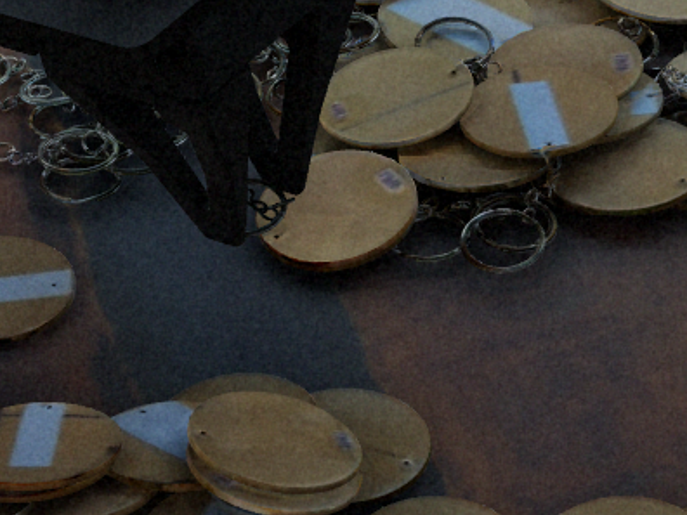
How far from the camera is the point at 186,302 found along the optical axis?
1191 mm

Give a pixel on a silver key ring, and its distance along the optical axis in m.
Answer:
[280,215], 1.177 m

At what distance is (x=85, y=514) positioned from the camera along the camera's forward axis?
3.586 ft

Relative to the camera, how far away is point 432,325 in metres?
1.18

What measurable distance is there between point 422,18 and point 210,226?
15.5 cm

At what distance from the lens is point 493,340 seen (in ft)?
3.85

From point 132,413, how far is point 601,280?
0.16 metres

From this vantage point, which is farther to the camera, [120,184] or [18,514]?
[120,184]

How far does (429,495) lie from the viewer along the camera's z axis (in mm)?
1119

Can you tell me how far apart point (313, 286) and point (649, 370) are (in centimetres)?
10.9

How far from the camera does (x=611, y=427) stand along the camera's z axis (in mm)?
1140

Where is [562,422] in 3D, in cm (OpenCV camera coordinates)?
(6.4, 4.8, 114.2)

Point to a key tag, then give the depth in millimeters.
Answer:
(524, 115), 1236 millimeters

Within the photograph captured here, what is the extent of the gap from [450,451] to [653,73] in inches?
7.69

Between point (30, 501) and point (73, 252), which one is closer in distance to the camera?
point (30, 501)

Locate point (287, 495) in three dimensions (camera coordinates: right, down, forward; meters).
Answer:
(-0.016, 0.067, 1.096)

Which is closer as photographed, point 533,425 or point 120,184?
point 533,425

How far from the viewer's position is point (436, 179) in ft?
3.99

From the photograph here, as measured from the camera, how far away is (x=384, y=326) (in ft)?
3.87
